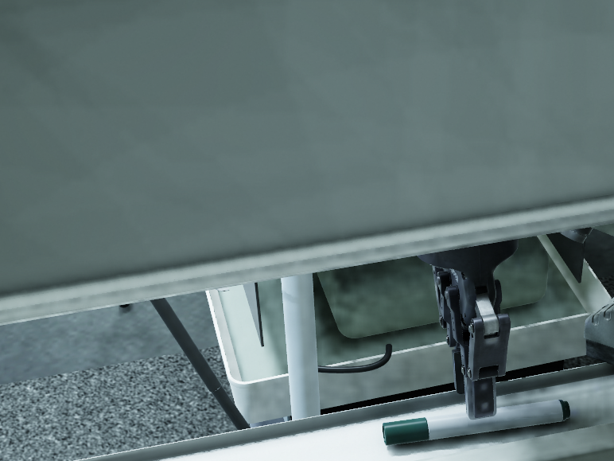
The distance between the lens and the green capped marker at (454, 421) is 87.4 centimeters.
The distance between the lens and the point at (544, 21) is 63.9 centimeters.
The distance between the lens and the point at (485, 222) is 71.3 centimeters.
